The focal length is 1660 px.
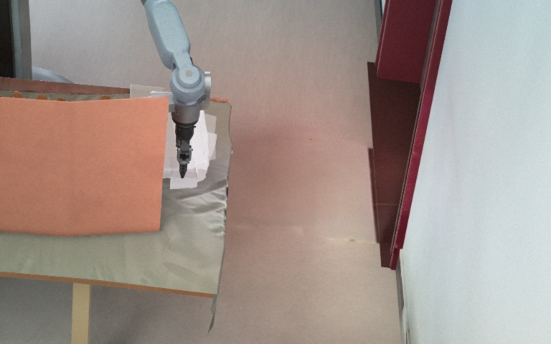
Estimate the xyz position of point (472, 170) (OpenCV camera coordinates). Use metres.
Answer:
(0.462, -0.003, 3.885)

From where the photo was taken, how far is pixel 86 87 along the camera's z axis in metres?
4.710

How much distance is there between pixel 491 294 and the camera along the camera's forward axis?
354.4cm

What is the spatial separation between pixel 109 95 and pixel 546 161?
1857 millimetres

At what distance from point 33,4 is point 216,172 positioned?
1.657m

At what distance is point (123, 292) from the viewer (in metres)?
4.808

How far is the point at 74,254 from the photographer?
417.9 centimetres

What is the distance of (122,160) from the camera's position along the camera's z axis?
13.455ft

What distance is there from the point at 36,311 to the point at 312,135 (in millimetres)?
1206

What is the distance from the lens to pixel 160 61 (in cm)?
568.5

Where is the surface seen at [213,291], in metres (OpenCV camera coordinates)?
(-0.155, 0.298, 4.140)

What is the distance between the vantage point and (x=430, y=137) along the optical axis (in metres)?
4.568

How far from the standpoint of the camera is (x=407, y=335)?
4.658 metres

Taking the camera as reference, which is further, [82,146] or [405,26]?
[405,26]

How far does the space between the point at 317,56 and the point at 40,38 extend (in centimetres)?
96.3

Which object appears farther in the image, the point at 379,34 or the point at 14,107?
the point at 379,34

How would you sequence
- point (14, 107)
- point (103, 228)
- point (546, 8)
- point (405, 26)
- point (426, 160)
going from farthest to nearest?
1. point (405, 26)
2. point (426, 160)
3. point (103, 228)
4. point (14, 107)
5. point (546, 8)
